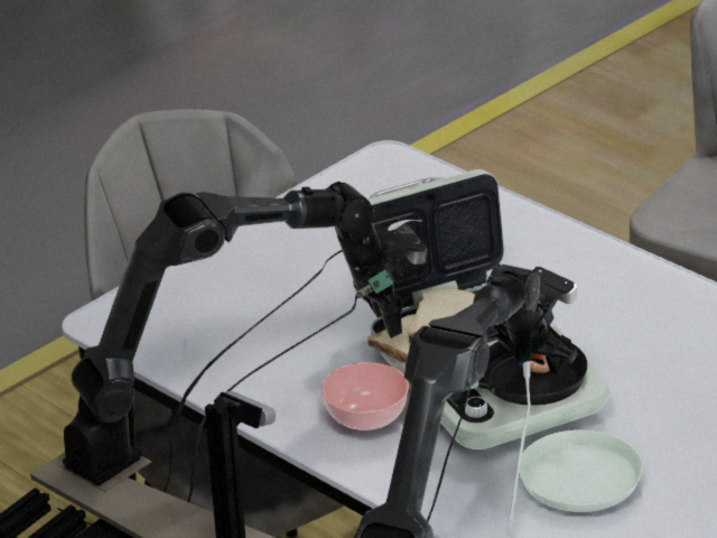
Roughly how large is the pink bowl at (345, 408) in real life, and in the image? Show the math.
Physical span ≈ 13.2 cm
Opposite edges: (322, 396), (406, 396)
Apparent span = 406 - 322 = 84 px
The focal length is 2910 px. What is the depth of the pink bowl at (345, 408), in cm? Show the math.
Distance = focal length * physical span / apparent span = 2910 * 13.2 / 84 = 457.3 cm
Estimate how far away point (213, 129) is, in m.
4.91
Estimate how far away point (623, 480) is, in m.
4.23
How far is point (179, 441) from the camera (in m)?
4.84
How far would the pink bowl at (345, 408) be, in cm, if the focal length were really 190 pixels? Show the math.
Distance = focal length * physical span / apparent span = 190 * 13.2 / 84 = 29.9 cm
